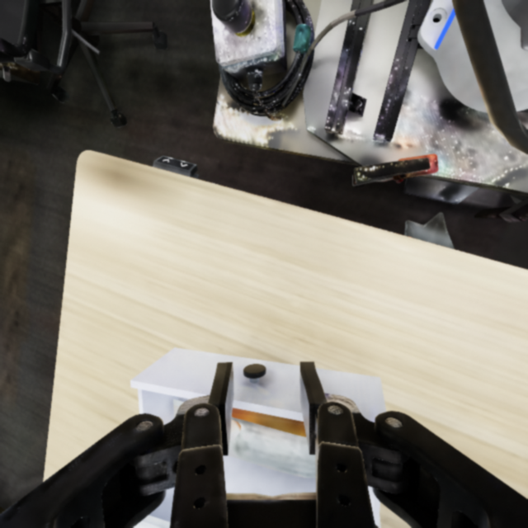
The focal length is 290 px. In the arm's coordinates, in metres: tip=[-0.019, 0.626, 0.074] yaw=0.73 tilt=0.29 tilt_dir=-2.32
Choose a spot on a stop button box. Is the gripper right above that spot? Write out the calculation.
Stop button box: at (263, 21)
Where the gripper would land: (310, 296)
Gap right in the picture ≈ -0.067 m
Gap up in the picture ≈ 0.293 m
Picture right, in the arm's axes = (cos(yaw), sin(yaw)) = (cos(0.73), sin(0.73)) = (0.745, 0.667)
Picture up, in the arm's axes = (-sin(yaw), cos(yaw)) = (-0.667, 0.745)
Move = gap right * picture right + gap up * picture up = -0.067 * (0.745, 0.667) + 0.293 * (-0.667, 0.745) = (-0.245, 0.174) m
New position = tip + move = (-0.019, 0.626) + (-0.245, 0.174) = (-0.264, 0.800) m
Length of the move = sqrt((-0.245)^2 + 0.174^2) = 0.301 m
Lined up (within 0.02 m)? 0.301 >= 0.02, so no
